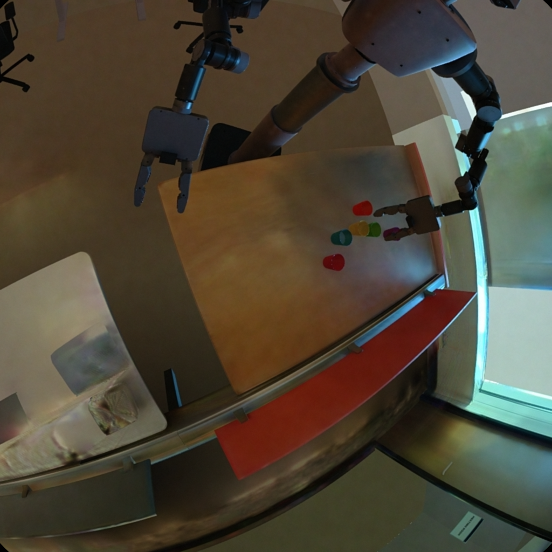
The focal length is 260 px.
The spot at 290,327 is at a depth of 1.155 m.
Taking depth into account, the spot at 290,327 and the spot at 420,222 are 0.715 m apart.
From the lens, the spot at 252,243 is about 1.064 m away.
Comparing the spot at 269,120 with the spot at 404,221, the nearer to the camera is the spot at 269,120.
The Euclidean distance from the spot at 252,243 to the spot at 249,370 measures 0.533 m.
The distance from the camera to the spot at 339,73 is 0.620 m.
